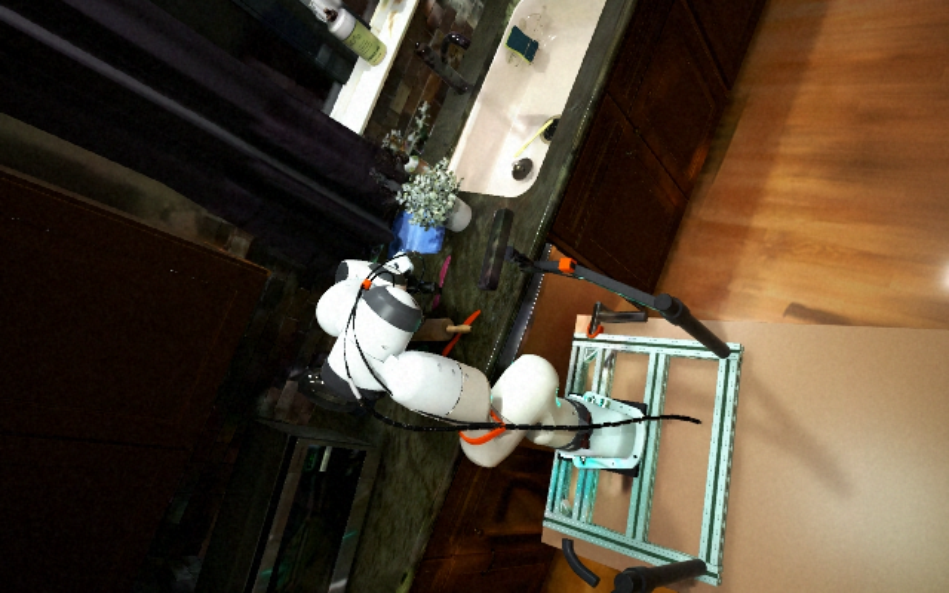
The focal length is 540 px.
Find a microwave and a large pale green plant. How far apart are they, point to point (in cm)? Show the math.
Microwave: at (280, 476), depth ≈ 135.8 cm
Large pale green plant: at (451, 217), depth ≈ 160.4 cm
Offset in the image plane ≈ 81.1 cm
Depth offset = 160.4 − 135.8 = 24.6 cm
Straight-line distance = √(offset in the image plane² + depth offset²) = √(81.1² + 24.6²) = 84.7 cm
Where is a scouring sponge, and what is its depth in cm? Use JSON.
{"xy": [512, 43], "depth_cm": 188.3}
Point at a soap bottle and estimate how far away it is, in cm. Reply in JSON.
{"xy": [362, 45], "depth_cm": 167.9}
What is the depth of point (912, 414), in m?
0.998
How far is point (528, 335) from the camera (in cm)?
149.2
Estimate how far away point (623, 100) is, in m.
1.618
